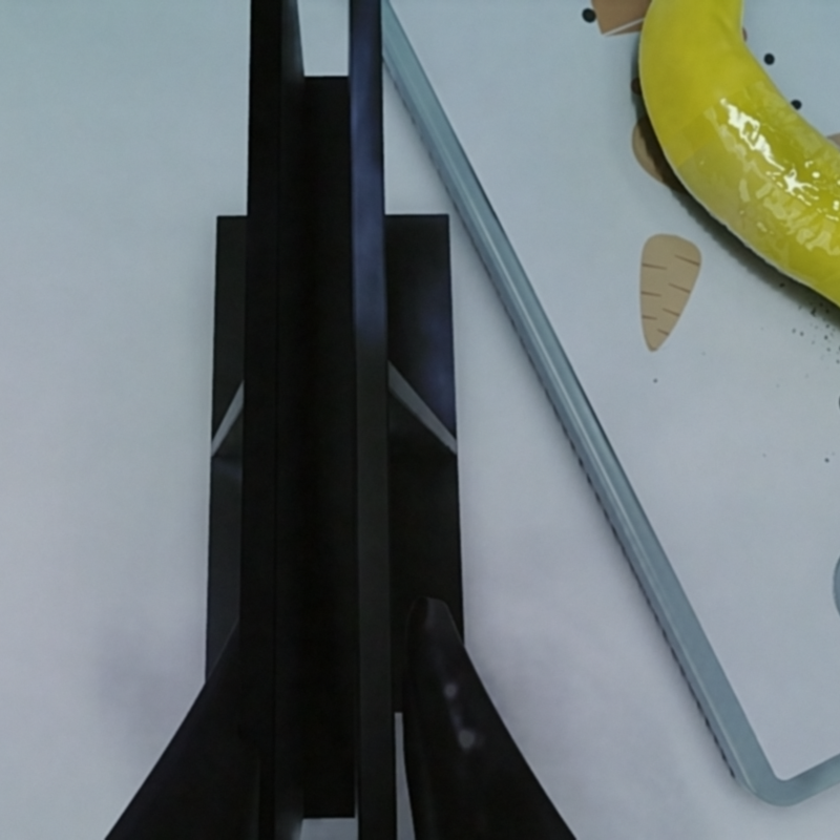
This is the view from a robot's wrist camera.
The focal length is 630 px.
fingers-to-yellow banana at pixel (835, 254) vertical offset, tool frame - up by 27 millimetres
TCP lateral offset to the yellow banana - right by 166 millimetres
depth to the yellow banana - 210 millimetres
